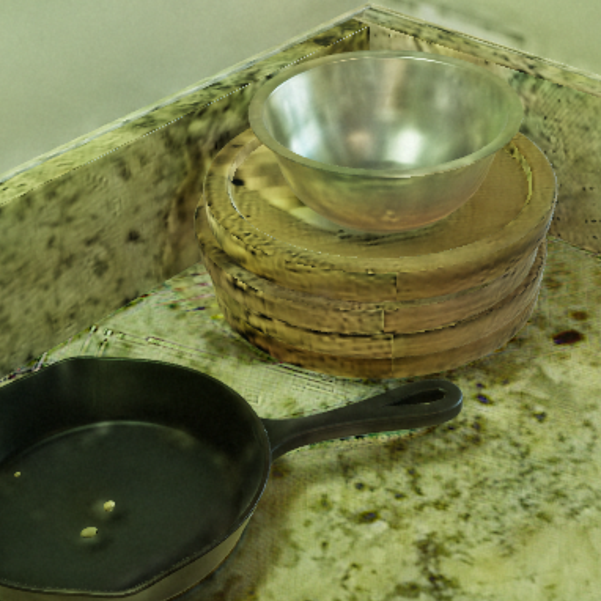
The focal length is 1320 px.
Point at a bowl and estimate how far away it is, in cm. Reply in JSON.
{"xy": [334, 136], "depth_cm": 72.7}
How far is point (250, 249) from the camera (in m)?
0.665
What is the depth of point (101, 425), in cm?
66.6
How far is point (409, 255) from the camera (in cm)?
66.1
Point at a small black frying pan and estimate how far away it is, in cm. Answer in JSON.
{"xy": [132, 501], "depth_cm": 62.1}
